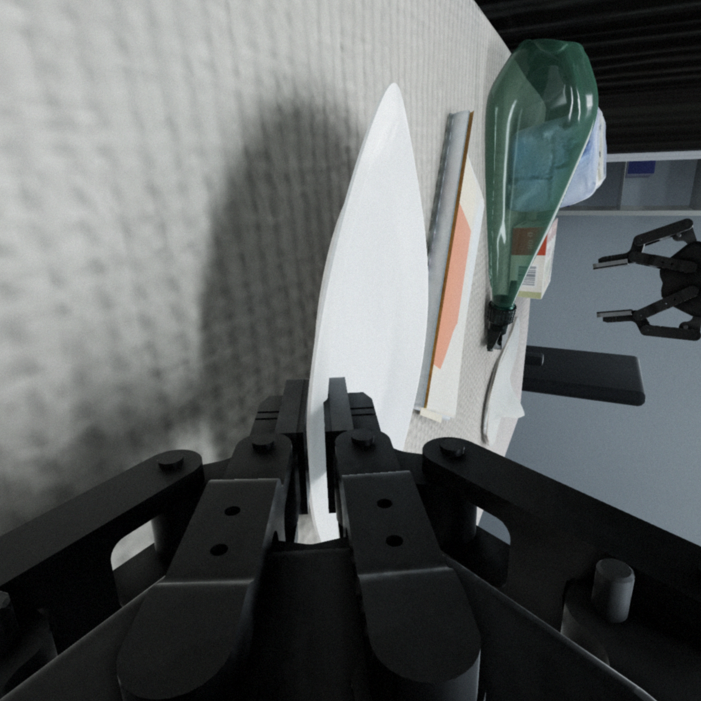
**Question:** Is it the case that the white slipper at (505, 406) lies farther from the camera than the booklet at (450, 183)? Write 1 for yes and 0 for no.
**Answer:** 1

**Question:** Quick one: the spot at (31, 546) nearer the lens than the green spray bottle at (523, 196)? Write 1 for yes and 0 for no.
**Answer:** 1

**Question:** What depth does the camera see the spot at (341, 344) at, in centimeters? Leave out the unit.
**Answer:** 18.6

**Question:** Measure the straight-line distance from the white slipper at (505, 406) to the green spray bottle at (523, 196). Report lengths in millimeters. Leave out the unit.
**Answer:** 331

